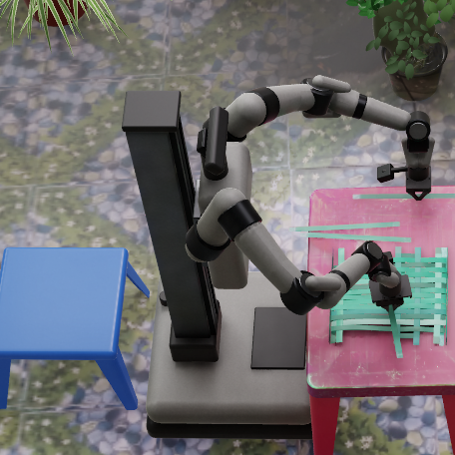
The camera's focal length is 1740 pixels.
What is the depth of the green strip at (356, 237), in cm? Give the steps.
True size ≈ 29.7 cm
Opposite edges: (300, 234), (411, 240)
Size in the image = √((411 − 300)² + (240 − 234)²) = 111 px
Distance from the camera = focal length × true size / size in the image = 1740 × 29.7 / 111 = 465.6 cm
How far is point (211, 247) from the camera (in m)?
4.12
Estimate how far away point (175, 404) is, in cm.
475.9
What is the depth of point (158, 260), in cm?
443.8
